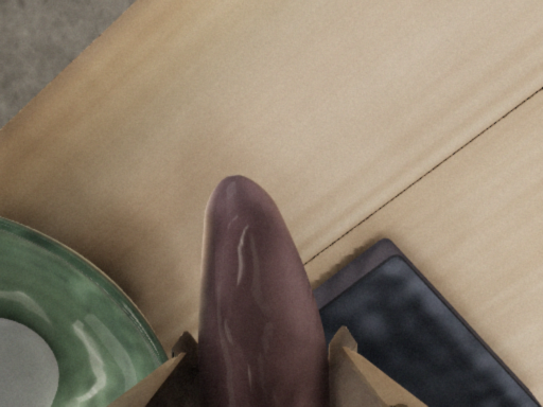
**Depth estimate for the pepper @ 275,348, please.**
12.9 cm

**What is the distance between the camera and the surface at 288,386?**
13.0 cm

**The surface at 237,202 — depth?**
13.0 cm

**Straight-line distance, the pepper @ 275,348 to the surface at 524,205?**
17.2 cm

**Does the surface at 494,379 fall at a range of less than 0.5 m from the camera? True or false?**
true

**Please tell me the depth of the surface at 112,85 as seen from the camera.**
22.6 cm

